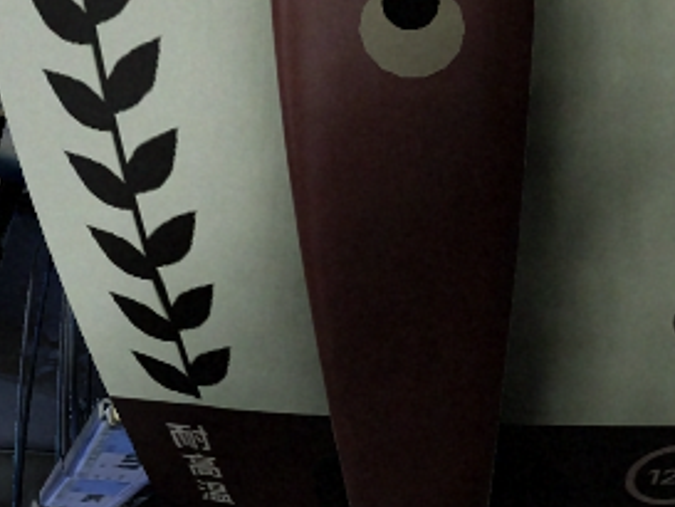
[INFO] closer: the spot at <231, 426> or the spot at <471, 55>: the spot at <471, 55>
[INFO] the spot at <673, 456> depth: 2.4 in
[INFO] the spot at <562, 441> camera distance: 2.5 in
